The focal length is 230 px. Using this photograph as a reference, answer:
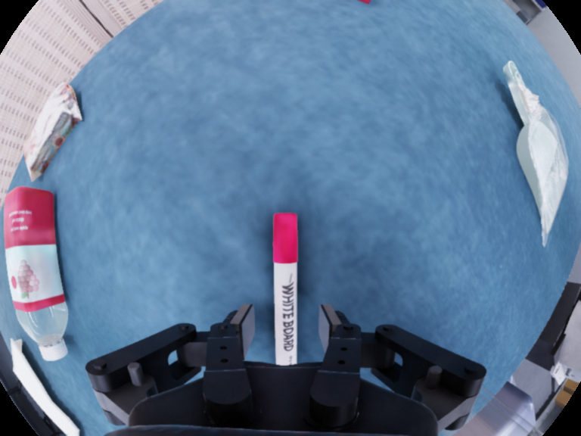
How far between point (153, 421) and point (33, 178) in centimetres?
33.3

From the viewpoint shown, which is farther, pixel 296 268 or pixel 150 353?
pixel 296 268

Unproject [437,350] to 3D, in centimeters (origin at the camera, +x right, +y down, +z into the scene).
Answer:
(5.6, 5.1, 6.4)

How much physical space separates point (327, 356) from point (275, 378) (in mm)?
19

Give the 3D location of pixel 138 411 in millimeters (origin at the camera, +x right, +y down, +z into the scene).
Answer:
(-40, 50, 35)

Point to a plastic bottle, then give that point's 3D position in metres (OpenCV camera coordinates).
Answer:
(36, 256), at (-0.260, 0.040, 0.128)

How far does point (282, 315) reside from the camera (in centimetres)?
14.6

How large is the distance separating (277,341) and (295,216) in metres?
0.090

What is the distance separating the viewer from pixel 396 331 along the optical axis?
0.288ft

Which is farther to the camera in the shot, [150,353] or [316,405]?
[150,353]

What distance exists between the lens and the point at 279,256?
148 mm

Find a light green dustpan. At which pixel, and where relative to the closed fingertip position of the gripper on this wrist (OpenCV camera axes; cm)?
(535,160), offset (27.4, -12.9, 0.5)

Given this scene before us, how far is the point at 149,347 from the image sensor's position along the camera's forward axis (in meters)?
0.068

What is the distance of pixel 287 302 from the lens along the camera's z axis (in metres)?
0.147

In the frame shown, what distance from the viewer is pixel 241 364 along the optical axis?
2.36 inches

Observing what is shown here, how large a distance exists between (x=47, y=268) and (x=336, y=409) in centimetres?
28.7

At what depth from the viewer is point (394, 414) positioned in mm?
39

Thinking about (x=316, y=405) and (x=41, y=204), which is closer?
(x=316, y=405)

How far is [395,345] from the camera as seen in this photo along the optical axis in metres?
0.078
